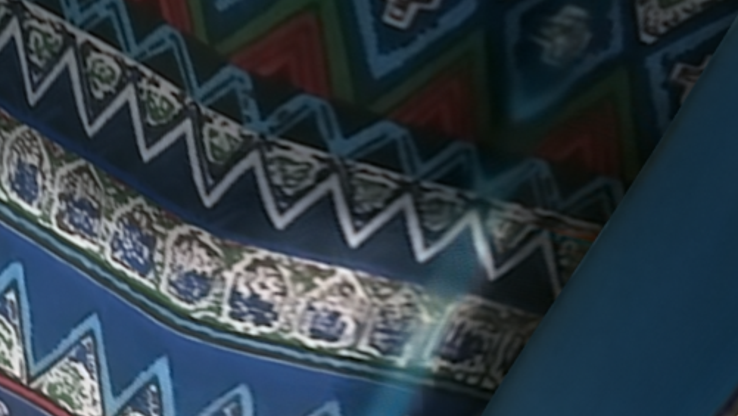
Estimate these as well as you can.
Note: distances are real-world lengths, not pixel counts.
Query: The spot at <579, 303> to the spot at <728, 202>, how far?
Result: 72 mm
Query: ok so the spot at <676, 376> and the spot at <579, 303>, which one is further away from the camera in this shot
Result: The spot at <579, 303>
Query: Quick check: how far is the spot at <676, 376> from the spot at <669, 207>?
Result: 58 mm
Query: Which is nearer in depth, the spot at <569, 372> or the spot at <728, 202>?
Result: The spot at <728, 202>
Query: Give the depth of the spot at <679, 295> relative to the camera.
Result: 175 mm
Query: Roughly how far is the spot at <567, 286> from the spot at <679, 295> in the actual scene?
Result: 85 mm
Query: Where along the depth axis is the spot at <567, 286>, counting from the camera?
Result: 260 mm
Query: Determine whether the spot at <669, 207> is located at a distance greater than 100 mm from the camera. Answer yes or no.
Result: Yes
